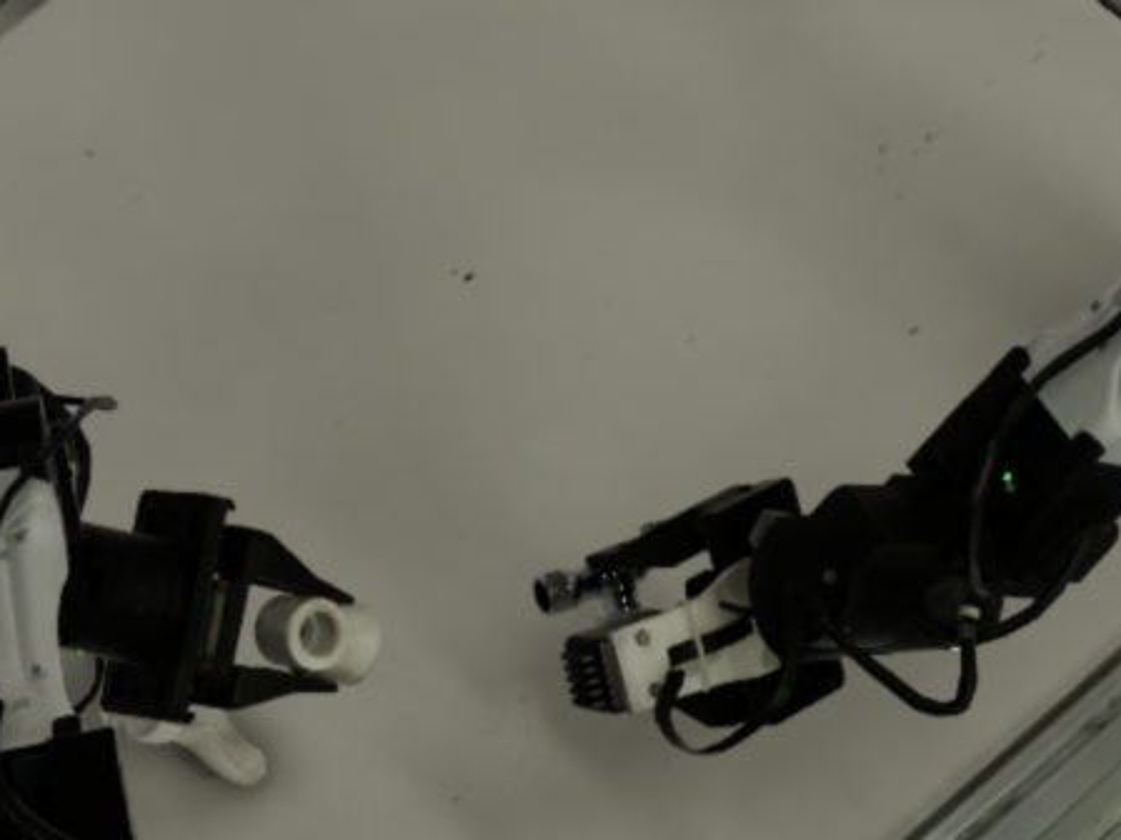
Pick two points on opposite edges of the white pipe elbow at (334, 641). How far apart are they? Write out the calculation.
Real size ≈ 6.0 cm
Edge pixels: (255, 629), (377, 648)
Apparent size = √((377 - 255)² + (648 - 629)²) = 123 px
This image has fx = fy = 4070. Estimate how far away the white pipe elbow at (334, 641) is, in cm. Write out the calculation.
Distance = focal length × real size / apparent size = 4070 × 6.0 / 123 = 198.5 cm
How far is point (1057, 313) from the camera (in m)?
2.131
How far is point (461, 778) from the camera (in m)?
2.007
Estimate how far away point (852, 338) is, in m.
2.131
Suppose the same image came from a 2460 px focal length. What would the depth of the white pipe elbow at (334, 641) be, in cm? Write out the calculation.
Distance = focal length × real size / apparent size = 2460 × 6.0 / 123 = 120.0 cm
